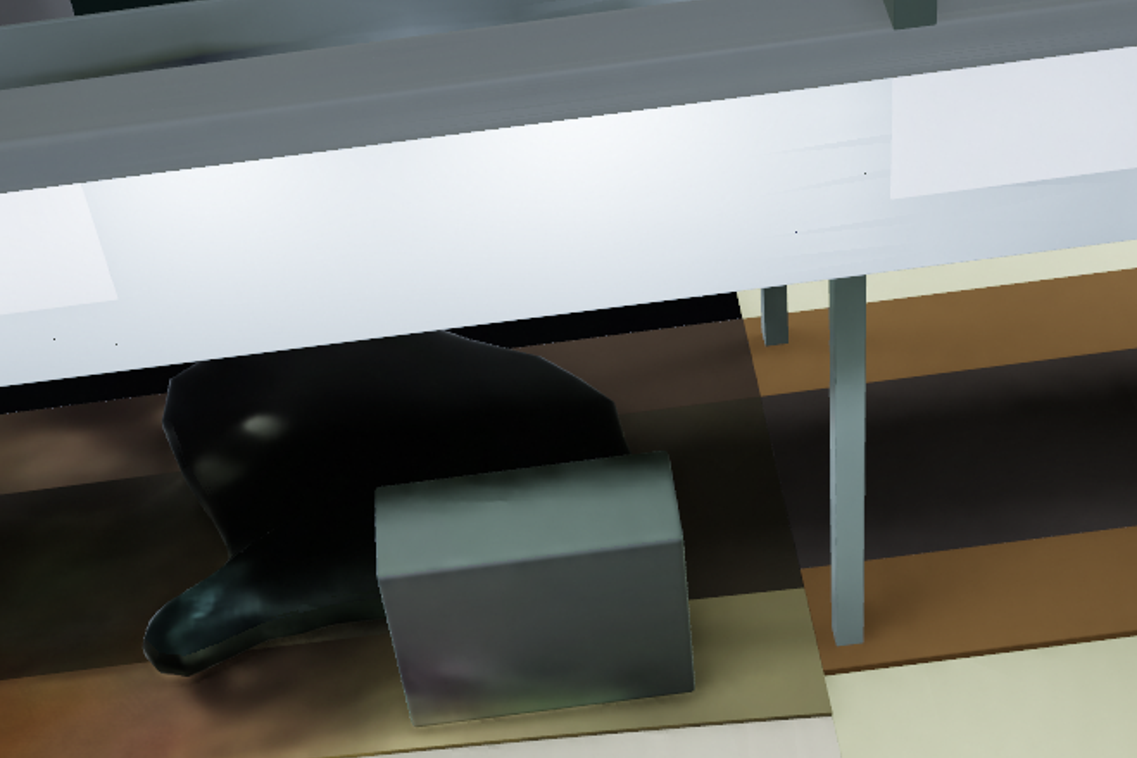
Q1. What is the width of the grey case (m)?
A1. 0.31 metres

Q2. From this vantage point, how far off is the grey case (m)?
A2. 2.14 metres

